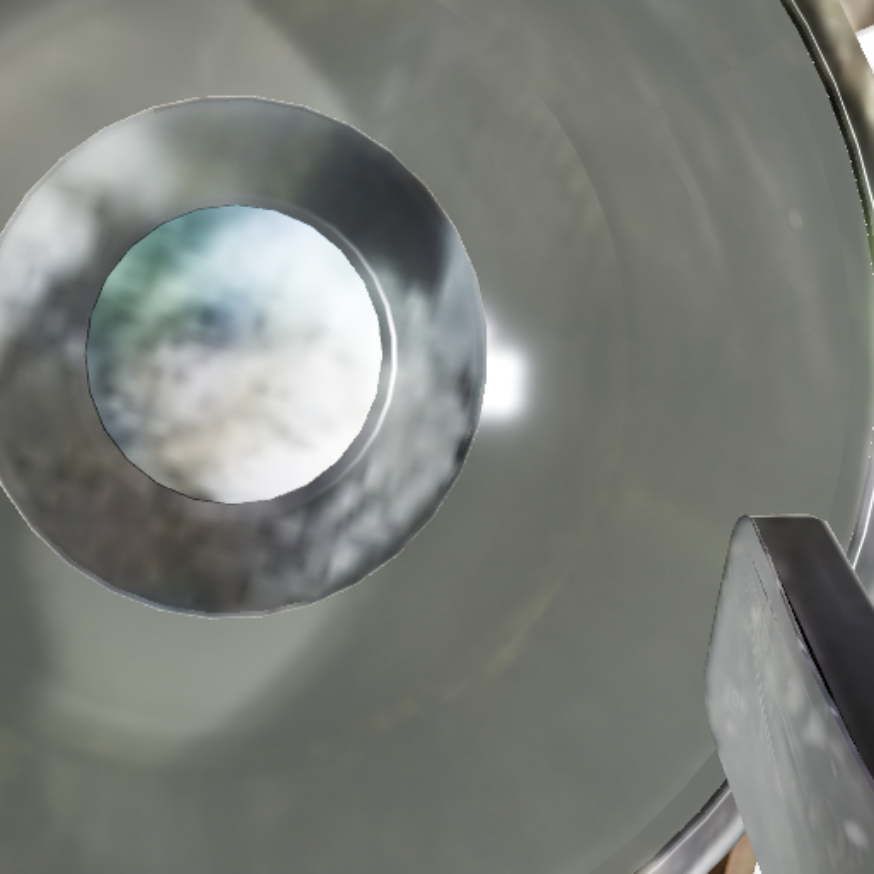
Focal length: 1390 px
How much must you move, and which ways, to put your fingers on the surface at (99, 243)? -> 17 mm to the left; 17 mm up; 25 mm forward
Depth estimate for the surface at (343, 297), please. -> About 139 mm
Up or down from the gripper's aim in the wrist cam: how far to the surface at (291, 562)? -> 12 mm down
